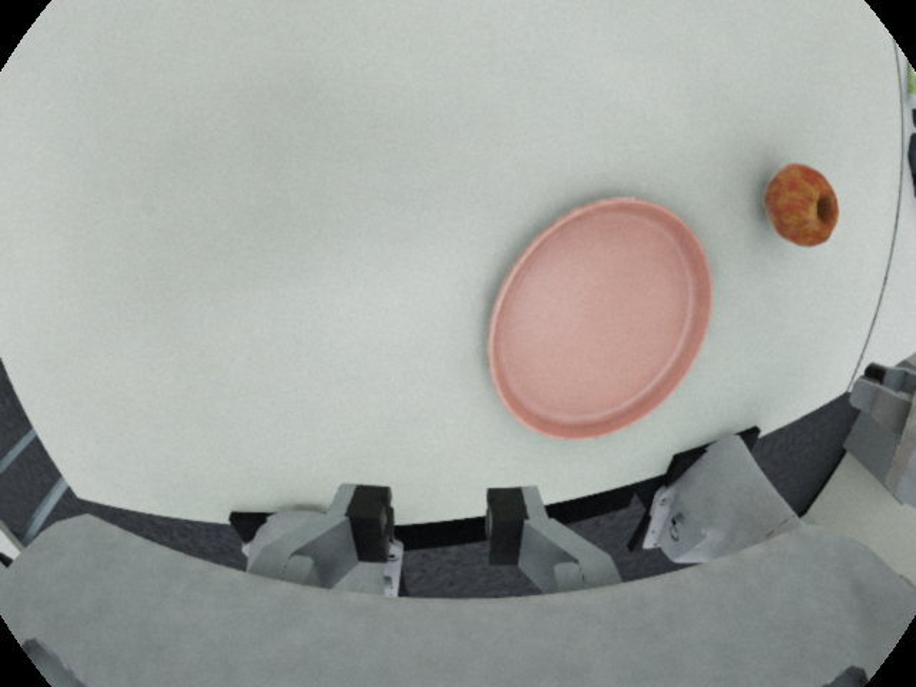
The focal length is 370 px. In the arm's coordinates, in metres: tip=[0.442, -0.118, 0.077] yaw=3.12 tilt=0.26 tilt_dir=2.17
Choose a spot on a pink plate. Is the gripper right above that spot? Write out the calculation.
Pink plate: pixel (597, 357)
Going straight down, the gripper lands at: (413, 311)
Error right in the picture: about 0.142 m
Error up in the picture: about -0.045 m
Picture right, in the arm's axes = (cos(yaw), sin(yaw)) = (cos(3.12), sin(3.12)) = (-1.000, 0.022)
Picture up, in the arm's axes = (-sin(yaw), cos(yaw)) = (-0.022, -1.000)
Move = error right * picture right + error up * picture up = 0.142 * (-1.000, 0.022) + (-0.045) * (-0.022, -1.000) = (-0.141, 0.048) m
Goal = tip + move = (0.442, -0.118) + (-0.141, 0.048) = (0.301, -0.070) m
Length of the move = sqrt((-0.141)^2 + 0.048^2) = 0.149 m
Lined up (within 0.02 m)? 0.149 >= 0.02, so no
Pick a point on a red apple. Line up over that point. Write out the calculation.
Red apple: pixel (809, 208)
Going straight down, the gripper lands at: (413, 311)
Error right in the picture: about 0.307 m
Error up in the picture: about 0.105 m
Picture right, in the arm's axes = (cos(yaw), sin(yaw)) = (cos(3.12), sin(3.12)) = (-1.000, 0.022)
Picture up, in the arm's axes = (-sin(yaw), cos(yaw)) = (-0.022, -1.000)
Move = error right * picture right + error up * picture up = 0.307 * (-1.000, 0.022) + 0.105 * (-0.022, -1.000) = (-0.309, -0.098) m
Goal = tip + move = (0.442, -0.118) + (-0.309, -0.098) = (0.133, -0.216) m
Length of the move = sqrt((-0.309)^2 + (-0.098)^2) = 0.324 m
Lined up before moving (within 0.02 m)? 0.324 >= 0.02, so no
